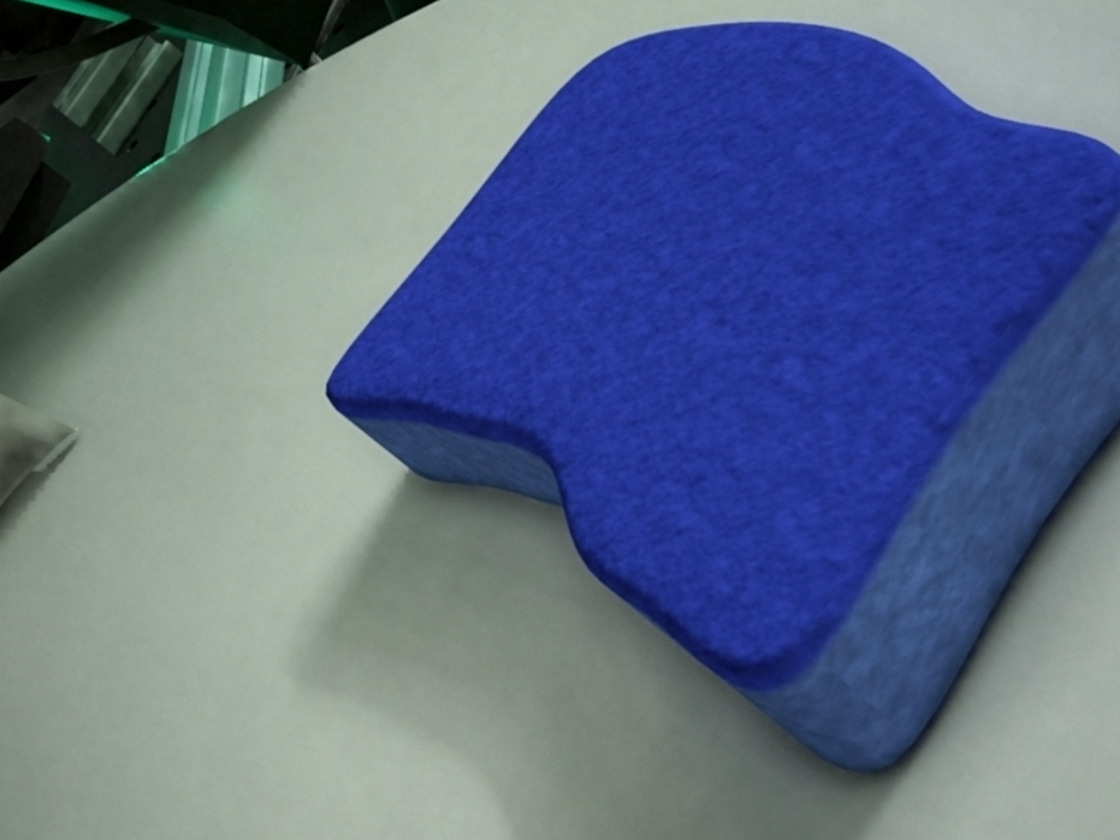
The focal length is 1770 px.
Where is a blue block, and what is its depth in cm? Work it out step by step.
Location: (787, 347)
Opposite edges: (603, 583), (950, 90)
Size in pixels = √((950 − 603)² + (583 − 90)²) = 603 px
Actual size ≈ 6.2 cm
Depth = focal length × actual size ÷ size in pixels = 1770 × 6.2 ÷ 603 = 18.2 cm
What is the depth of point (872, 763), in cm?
15.9
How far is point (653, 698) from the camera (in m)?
0.187
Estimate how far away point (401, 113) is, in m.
0.337
